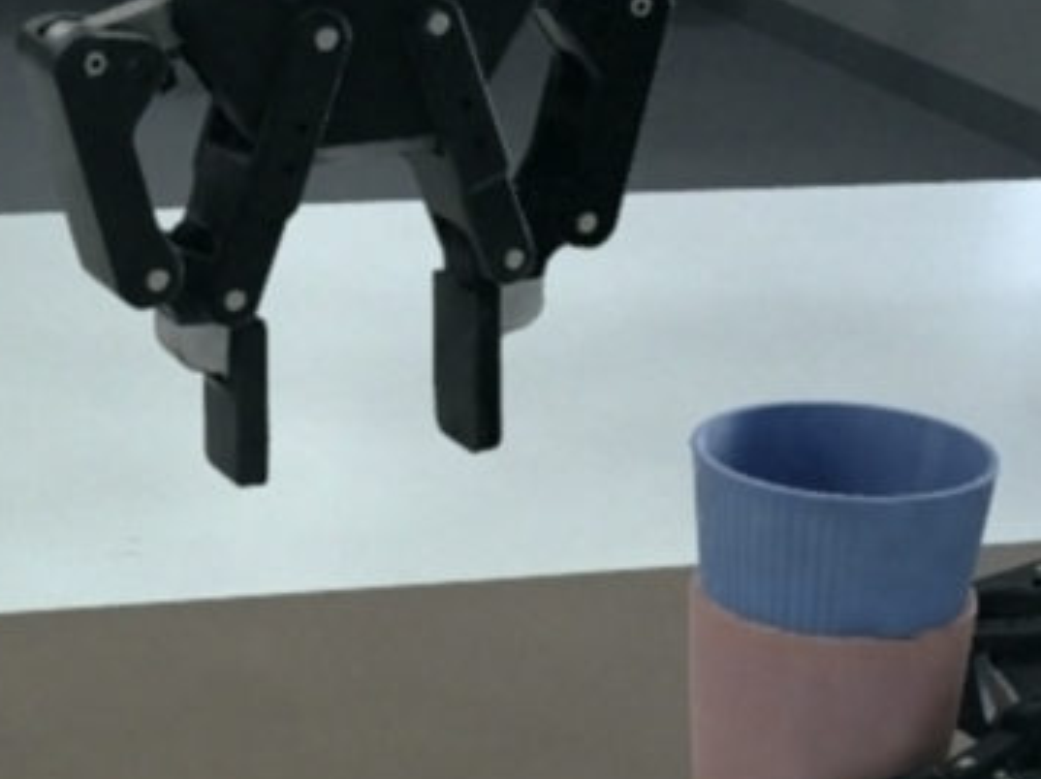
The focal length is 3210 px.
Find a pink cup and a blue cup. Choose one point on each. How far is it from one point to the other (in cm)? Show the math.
Pink cup: at (902, 693), depth ~ 86.4 cm
Blue cup: at (873, 545), depth ~ 84.4 cm
Difference across the image ~ 4.2 cm
Depth difference = 86.4 - 84.4 = 2.0 cm
Straight-line distance = sqrt(difference across the image**2 + depth difference**2) = sqrt(4.2**2 + 2.0**2) = 4.7 cm
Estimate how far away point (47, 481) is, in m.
1.399
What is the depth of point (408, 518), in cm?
137.4
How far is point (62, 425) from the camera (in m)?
1.473
